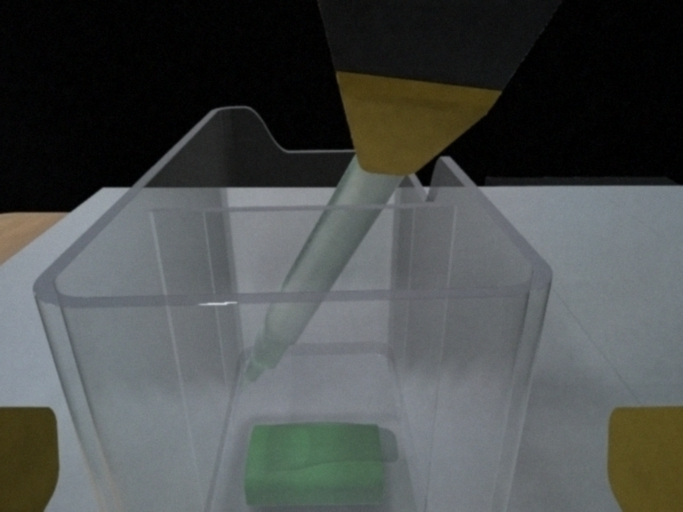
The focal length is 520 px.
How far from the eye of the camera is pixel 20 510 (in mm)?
82

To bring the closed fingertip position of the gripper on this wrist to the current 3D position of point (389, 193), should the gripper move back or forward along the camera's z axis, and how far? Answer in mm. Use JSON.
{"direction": "forward", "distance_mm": 60}

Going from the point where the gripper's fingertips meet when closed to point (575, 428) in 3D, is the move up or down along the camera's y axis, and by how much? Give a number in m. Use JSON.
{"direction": "down", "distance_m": 0.027}

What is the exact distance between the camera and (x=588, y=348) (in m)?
0.220

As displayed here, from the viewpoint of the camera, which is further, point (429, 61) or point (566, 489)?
point (566, 489)

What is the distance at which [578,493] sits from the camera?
0.154m

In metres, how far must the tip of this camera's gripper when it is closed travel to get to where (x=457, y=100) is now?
0.073

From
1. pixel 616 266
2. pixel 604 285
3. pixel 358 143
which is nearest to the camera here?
pixel 358 143

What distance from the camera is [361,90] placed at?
0.110 metres

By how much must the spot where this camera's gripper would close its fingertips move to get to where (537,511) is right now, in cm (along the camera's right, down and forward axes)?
(5.7, 4.1, 5.5)

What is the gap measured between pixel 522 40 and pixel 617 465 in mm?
83

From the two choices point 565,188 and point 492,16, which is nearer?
point 492,16

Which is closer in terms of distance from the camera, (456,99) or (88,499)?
(456,99)

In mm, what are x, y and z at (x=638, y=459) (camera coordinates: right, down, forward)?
(47, 32, 83)

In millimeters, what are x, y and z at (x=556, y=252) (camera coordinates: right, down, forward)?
(126, -2, 307)

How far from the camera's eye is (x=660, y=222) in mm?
348

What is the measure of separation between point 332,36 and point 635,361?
0.182m

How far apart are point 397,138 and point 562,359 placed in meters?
0.135

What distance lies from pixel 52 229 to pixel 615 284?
33.9cm

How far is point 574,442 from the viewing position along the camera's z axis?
17.2 centimetres

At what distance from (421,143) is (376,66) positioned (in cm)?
2.5

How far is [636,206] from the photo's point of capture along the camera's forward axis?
0.376m

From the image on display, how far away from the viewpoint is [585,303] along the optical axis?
0.253m

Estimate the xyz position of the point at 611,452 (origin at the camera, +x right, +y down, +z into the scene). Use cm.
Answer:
(4.7, 3.4, 9.2)

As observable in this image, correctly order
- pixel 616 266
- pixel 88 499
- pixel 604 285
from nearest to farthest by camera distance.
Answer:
1. pixel 88 499
2. pixel 604 285
3. pixel 616 266

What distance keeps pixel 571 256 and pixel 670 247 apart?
6.5 centimetres

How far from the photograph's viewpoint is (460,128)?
0.120 metres
